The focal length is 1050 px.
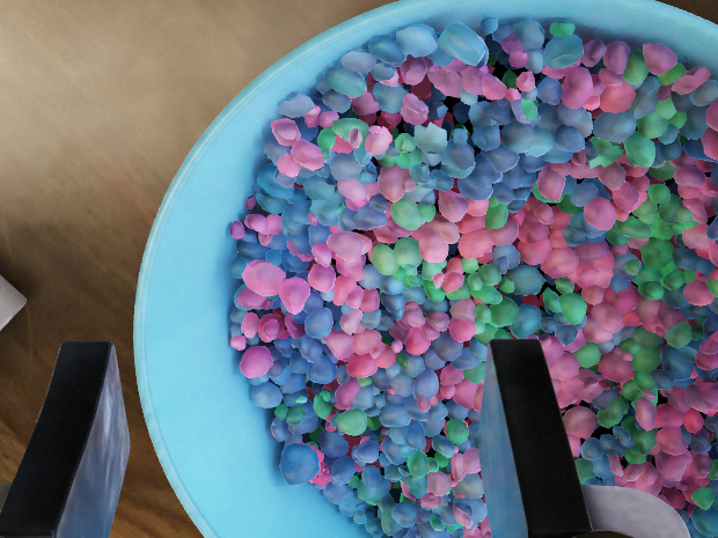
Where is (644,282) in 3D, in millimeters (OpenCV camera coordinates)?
(71, 3, 263)

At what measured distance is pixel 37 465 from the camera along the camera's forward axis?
0.411 feet

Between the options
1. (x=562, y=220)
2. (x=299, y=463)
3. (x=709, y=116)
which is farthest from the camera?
(x=299, y=463)

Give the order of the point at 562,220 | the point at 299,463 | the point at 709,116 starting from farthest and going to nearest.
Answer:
1. the point at 299,463
2. the point at 562,220
3. the point at 709,116

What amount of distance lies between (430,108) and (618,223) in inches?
2.20

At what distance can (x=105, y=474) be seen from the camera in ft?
0.463

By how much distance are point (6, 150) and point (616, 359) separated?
18.1cm

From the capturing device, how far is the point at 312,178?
25.2 cm

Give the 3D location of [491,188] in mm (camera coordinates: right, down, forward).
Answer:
(31, -19, 248)

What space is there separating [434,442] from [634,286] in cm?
6.5

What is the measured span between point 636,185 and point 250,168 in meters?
0.092

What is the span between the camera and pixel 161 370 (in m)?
0.254

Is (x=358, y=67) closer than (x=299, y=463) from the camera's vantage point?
Yes

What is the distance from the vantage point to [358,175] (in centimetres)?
24.6

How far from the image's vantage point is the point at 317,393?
28.6cm

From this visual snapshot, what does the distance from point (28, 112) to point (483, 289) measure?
140 mm

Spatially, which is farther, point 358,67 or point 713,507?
point 713,507

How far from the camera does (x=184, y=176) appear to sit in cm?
22.9

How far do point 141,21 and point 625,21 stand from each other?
135 millimetres

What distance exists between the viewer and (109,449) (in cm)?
14.3

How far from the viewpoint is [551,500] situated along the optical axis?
122 mm

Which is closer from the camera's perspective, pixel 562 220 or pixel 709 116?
pixel 709 116

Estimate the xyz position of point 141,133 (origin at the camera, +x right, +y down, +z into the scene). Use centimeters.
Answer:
(-6.2, -3.8, 29.8)
